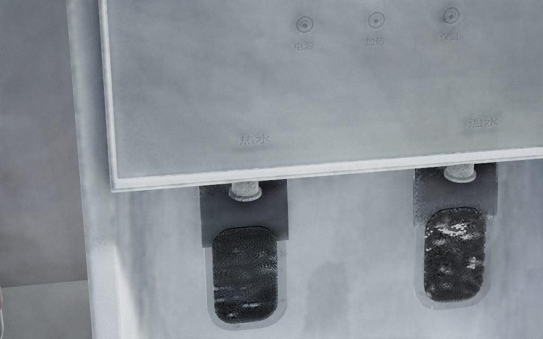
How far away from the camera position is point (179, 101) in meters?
0.497

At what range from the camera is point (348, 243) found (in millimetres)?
624

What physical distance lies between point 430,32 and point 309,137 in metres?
0.067

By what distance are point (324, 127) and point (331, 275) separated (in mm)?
138

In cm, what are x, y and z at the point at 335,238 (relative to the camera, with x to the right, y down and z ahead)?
(3.3, 3.5, 62.1)

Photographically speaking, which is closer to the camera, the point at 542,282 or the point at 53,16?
the point at 542,282

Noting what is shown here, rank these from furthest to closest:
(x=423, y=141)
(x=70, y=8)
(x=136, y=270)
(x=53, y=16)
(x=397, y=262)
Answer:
1. (x=53, y=16)
2. (x=397, y=262)
3. (x=136, y=270)
4. (x=423, y=141)
5. (x=70, y=8)

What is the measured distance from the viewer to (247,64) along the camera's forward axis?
1.622ft

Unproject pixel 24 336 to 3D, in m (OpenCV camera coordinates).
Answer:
(-0.159, 0.107, 0.781)

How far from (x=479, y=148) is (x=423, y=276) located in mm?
80

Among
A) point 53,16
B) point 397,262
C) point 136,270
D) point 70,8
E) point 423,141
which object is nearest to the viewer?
point 70,8

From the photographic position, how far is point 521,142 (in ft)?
1.753

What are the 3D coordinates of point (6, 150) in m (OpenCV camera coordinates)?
(-0.171, -0.012, 0.783)

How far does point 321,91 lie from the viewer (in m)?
0.506

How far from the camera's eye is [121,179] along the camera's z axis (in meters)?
0.510

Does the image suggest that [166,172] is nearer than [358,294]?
Yes

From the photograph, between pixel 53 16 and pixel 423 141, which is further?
pixel 53 16

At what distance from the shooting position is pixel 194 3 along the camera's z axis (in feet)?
1.569

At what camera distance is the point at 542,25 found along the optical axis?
509 mm

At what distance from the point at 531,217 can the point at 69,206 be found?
12.99 inches

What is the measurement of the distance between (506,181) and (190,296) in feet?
0.564

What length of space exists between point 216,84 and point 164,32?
0.032 meters

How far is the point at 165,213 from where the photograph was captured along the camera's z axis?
596 millimetres
